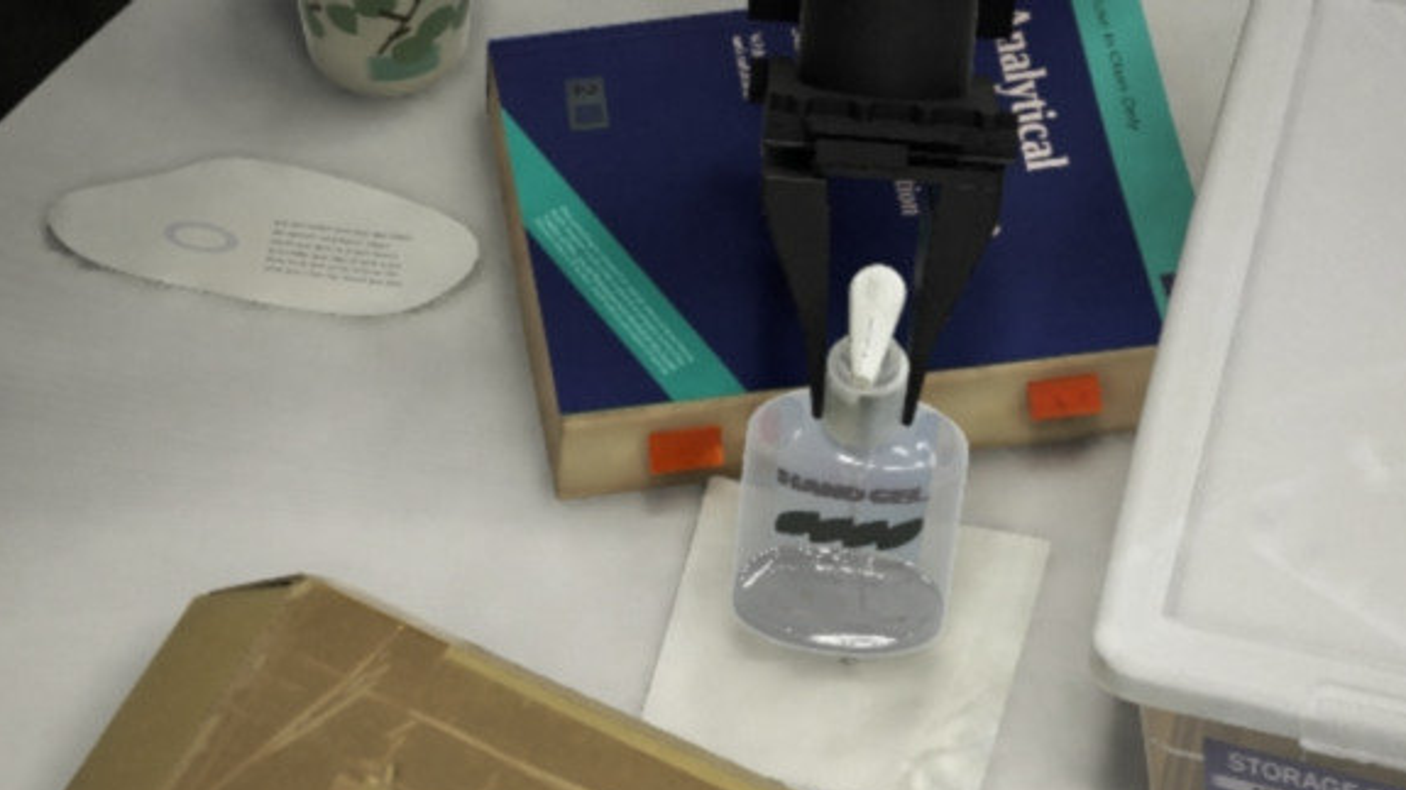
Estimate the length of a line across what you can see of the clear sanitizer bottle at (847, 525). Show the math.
Physical size ~ 7.2 cm
Edges: (738, 513), (956, 537)
Size in pixels = sqrt((956 - 738)**2 + (537 - 513)**2) = 219 px
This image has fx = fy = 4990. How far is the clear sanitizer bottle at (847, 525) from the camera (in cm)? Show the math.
Distance = focal length * physical size / size in pixels = 4990 * 7.2 / 219 = 164.1 cm
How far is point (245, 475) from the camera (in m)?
1.760
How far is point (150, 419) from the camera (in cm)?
177.4
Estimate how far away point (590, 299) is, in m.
1.753
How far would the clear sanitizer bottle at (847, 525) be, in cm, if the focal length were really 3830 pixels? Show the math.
Distance = focal length * physical size / size in pixels = 3830 * 7.2 / 219 = 125.9 cm
